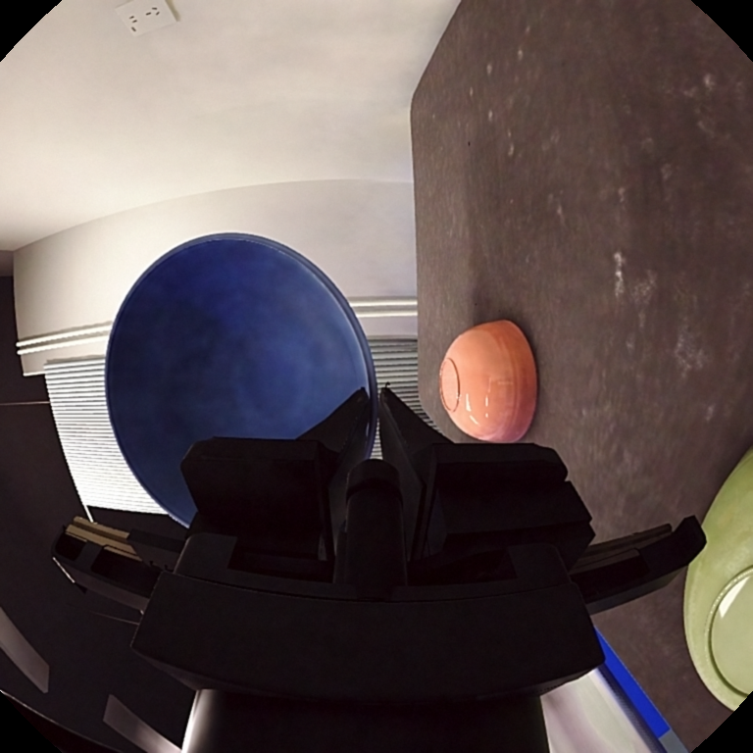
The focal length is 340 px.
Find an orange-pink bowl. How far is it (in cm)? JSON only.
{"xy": [500, 410], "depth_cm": 32.4}
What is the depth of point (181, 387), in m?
0.190
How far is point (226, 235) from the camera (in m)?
0.127
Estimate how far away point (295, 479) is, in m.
0.056
